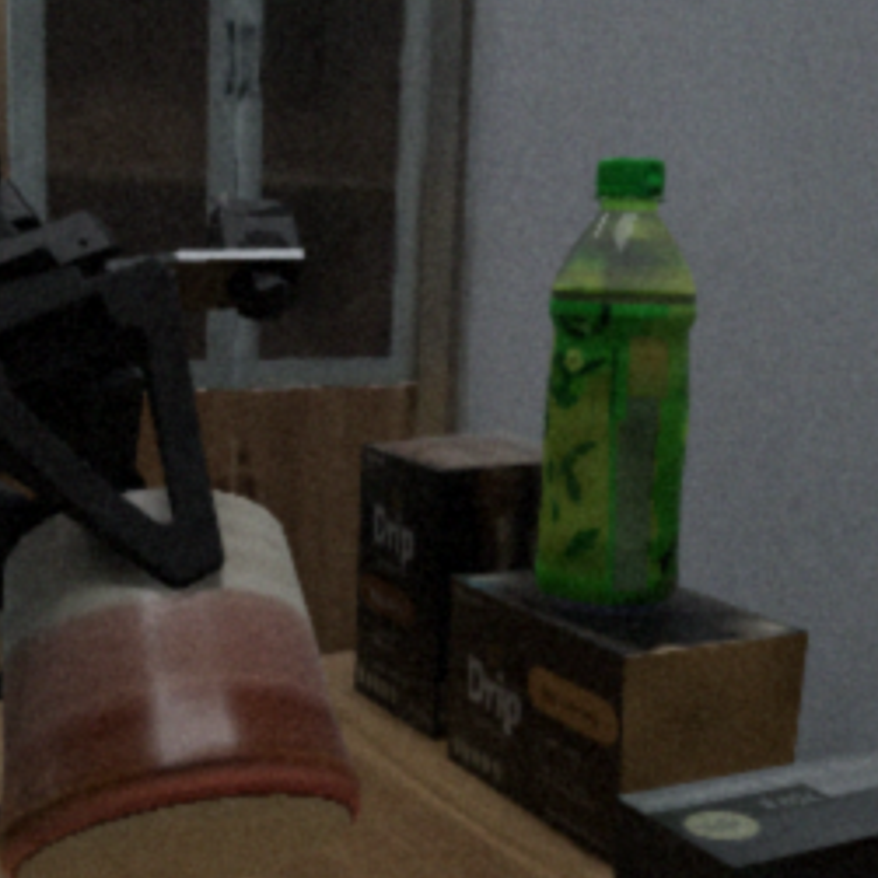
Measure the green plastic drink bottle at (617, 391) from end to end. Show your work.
Physical size ≈ 18.5 cm
Edge pixels: (605, 614), (628, 196)
Size in the image = √((628 − 605)² + (614 − 196)²) = 419 px
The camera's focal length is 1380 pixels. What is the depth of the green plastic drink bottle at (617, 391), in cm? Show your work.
Depth = focal length × physical size ÷ size in the image = 1380 × 18.5 ÷ 419 = 60.9 cm
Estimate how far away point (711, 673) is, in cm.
58.9
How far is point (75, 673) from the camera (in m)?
0.317
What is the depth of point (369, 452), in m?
0.775
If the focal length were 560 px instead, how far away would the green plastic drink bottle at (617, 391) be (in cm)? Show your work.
Depth = focal length × physical size ÷ size in the image = 560 × 18.5 ÷ 419 = 24.7 cm
